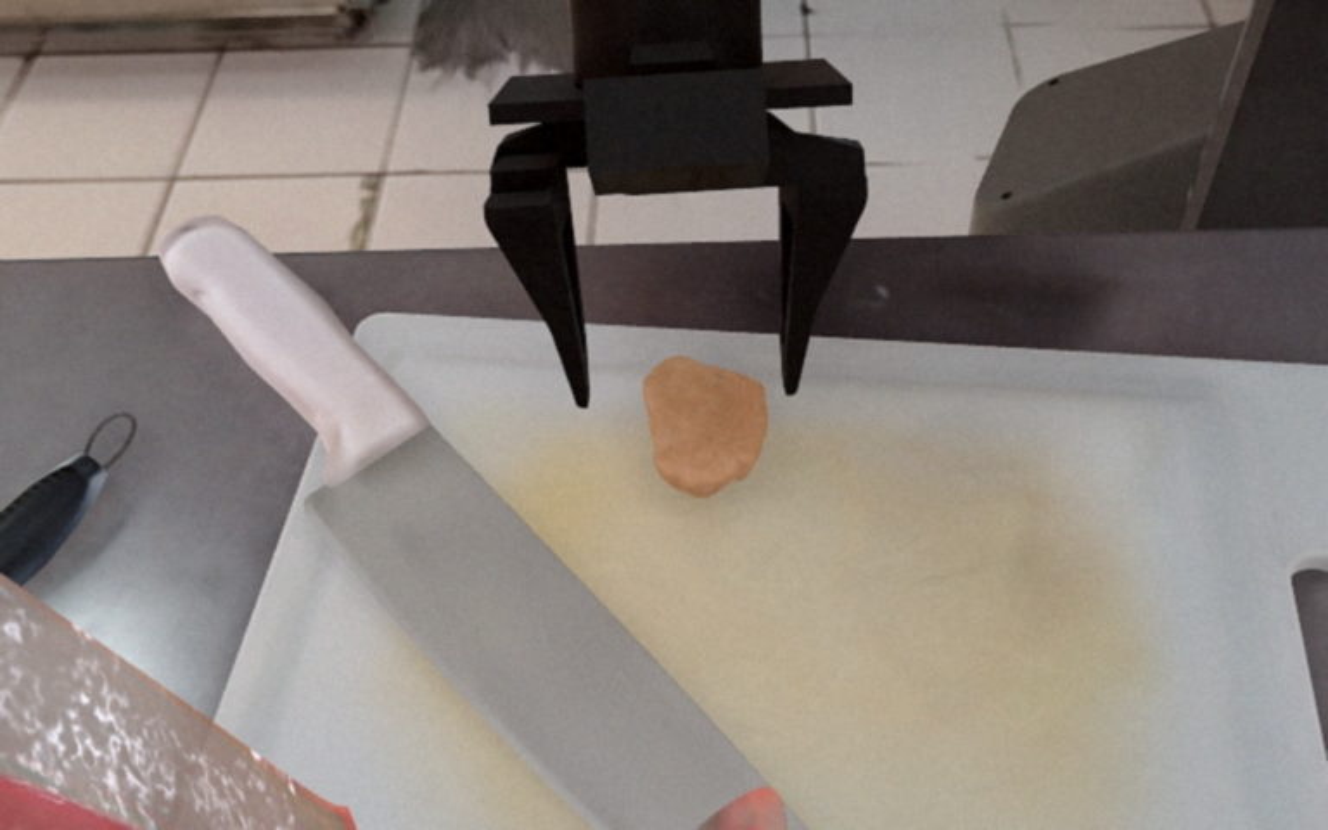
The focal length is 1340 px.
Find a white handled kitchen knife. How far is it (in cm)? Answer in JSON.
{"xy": [630, 709], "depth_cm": 38.0}
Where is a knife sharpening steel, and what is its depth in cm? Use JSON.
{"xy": [42, 519], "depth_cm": 42.9}
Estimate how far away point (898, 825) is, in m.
0.359
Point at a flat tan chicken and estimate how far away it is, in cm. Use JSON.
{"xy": [713, 429], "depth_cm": 43.2}
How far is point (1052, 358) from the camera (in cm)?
46.1
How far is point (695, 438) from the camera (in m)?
0.427
